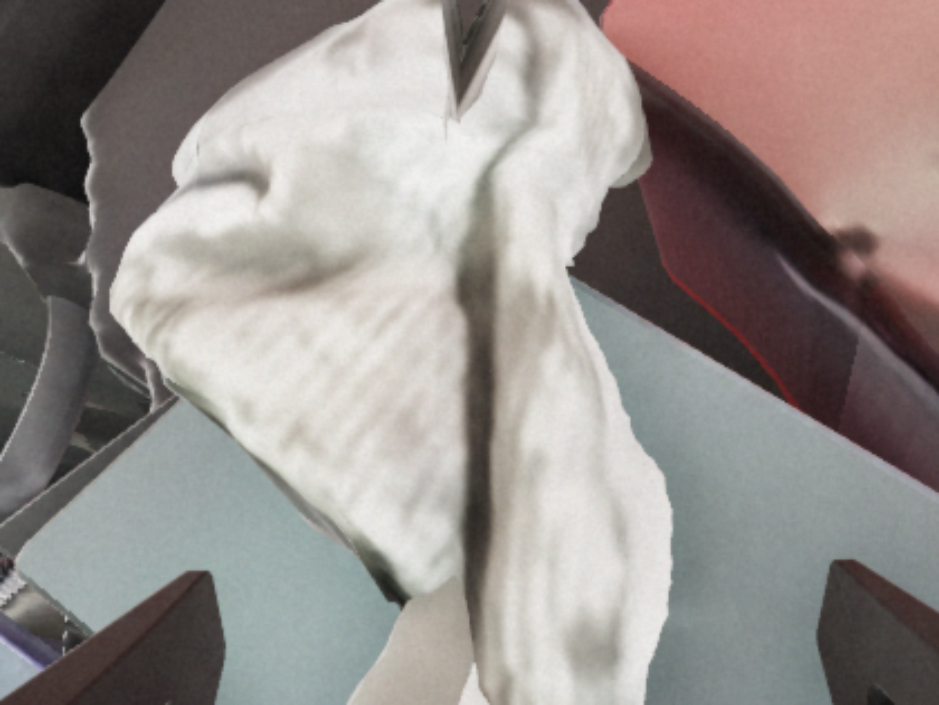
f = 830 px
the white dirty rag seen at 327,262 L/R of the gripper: left
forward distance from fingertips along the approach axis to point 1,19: 35.5 centimetres
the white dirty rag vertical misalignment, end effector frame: up by 3.3 centimetres
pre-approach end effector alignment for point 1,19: left by 24.8 centimetres; up by 3.5 centimetres
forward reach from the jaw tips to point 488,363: 1.9 centimetres
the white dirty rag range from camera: 12.3 centimetres
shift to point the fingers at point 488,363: left by 0.4 centimetres; up by 2.4 centimetres
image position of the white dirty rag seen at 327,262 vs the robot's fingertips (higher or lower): higher
